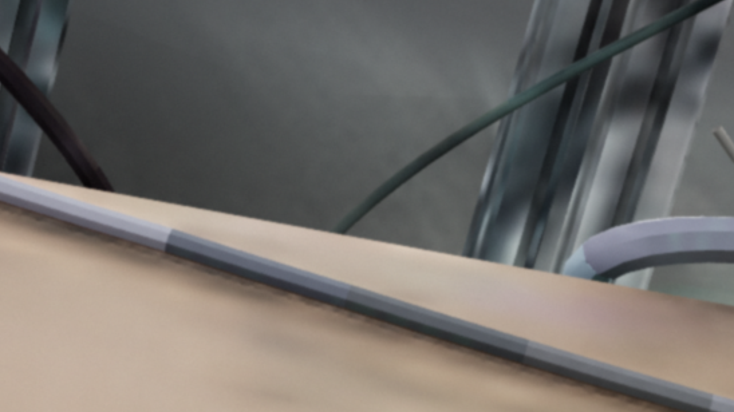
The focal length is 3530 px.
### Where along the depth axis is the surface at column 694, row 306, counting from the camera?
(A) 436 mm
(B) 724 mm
B

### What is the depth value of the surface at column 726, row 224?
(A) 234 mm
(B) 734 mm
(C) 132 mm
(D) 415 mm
B

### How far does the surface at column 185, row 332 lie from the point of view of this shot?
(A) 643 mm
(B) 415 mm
A

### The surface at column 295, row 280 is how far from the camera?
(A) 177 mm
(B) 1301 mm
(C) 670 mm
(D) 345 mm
C

